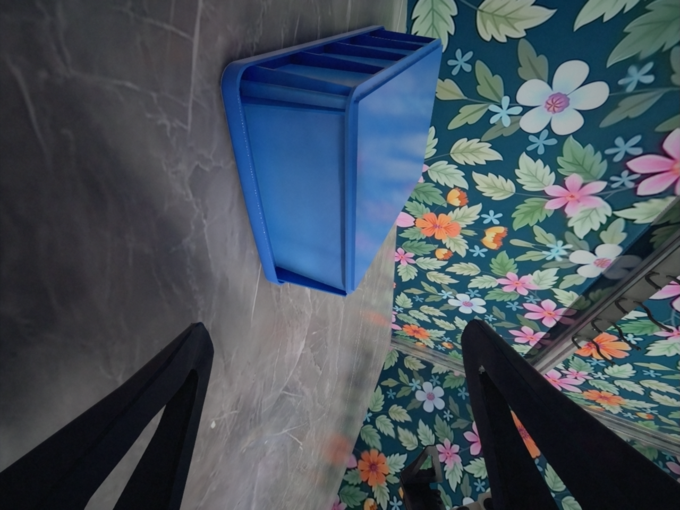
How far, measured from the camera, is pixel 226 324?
0.184 m

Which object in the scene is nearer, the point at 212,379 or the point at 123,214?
the point at 123,214

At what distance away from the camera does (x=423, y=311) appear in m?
0.878

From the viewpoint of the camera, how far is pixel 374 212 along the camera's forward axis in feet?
0.624

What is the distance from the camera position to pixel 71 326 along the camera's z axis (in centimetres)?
10.6

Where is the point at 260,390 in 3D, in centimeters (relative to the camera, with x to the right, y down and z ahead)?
(-6.3, 10.8, 24.9)

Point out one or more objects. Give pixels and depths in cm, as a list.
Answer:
- blue bin (339,104): 12.7 cm

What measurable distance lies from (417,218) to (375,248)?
1.356 feet

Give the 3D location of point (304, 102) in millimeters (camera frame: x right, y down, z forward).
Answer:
(-15, -65, 133)

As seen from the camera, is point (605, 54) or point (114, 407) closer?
point (114, 407)

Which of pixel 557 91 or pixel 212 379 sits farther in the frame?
pixel 557 91

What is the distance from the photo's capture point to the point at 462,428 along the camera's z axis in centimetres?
93.0

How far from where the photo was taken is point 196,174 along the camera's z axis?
136mm

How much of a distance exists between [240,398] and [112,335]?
0.127 m

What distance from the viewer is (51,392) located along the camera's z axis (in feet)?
0.347

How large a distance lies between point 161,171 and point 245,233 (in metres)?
0.063

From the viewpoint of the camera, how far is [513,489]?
90 mm

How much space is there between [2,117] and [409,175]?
0.763 feet
